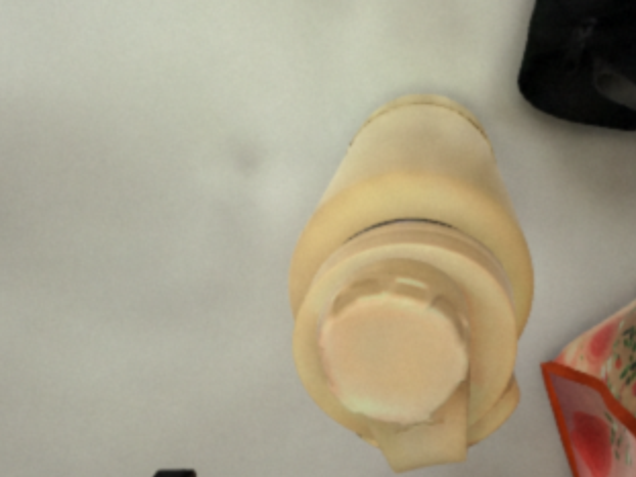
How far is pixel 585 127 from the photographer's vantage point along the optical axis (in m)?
0.39

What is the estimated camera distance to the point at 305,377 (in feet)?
0.70

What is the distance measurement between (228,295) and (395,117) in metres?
0.20

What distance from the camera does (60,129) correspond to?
45.5 cm

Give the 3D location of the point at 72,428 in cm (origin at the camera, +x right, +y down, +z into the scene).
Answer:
(-16.9, 13.1, 53.6)

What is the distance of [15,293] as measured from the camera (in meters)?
0.50

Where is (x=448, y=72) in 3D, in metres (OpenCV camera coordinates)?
(0.083, -0.106, 0.397)

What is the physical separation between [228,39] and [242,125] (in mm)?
56

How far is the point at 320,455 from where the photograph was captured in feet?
1.68

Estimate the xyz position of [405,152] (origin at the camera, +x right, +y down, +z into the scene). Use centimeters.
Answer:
(3.5, -3.5, 25.7)

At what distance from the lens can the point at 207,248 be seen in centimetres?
46.8

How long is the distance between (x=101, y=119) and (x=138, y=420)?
22.0cm

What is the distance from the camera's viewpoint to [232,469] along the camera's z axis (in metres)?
0.53

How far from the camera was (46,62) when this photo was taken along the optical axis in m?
0.44

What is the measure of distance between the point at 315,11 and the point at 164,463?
0.35m

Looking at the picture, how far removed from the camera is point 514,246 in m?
0.22
